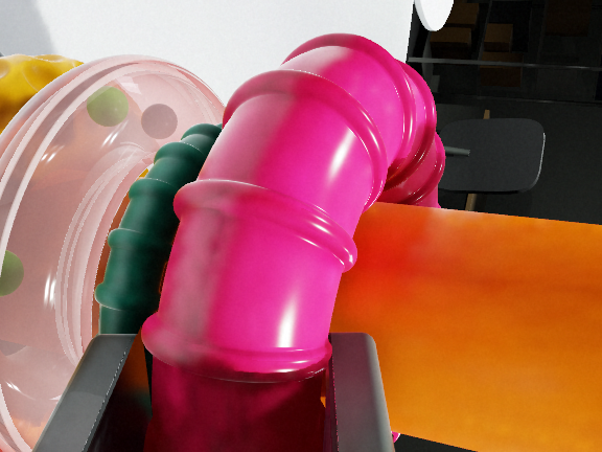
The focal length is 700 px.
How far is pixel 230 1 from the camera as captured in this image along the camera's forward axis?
1.097 ft

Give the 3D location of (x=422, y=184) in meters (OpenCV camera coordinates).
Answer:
(0.024, -0.008, 0.140)

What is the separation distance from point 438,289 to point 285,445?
0.104ft

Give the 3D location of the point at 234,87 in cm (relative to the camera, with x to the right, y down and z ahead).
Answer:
(-3.3, -6.9, 34.9)

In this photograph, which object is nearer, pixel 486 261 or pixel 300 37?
pixel 486 261

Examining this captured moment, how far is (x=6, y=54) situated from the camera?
208 mm

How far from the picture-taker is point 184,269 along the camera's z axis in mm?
91

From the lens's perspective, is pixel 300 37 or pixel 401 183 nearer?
pixel 401 183

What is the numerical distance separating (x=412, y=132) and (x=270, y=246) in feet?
0.128

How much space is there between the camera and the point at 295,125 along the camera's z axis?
95mm

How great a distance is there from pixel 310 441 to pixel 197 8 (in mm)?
247

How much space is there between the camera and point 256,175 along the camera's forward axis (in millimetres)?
91

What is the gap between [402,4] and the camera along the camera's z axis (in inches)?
25.49

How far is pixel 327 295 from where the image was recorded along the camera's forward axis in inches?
3.70

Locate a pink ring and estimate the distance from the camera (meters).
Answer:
(369, 134), 0.099 meters

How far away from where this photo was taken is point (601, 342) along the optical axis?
0.095m

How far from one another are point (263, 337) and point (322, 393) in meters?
0.029
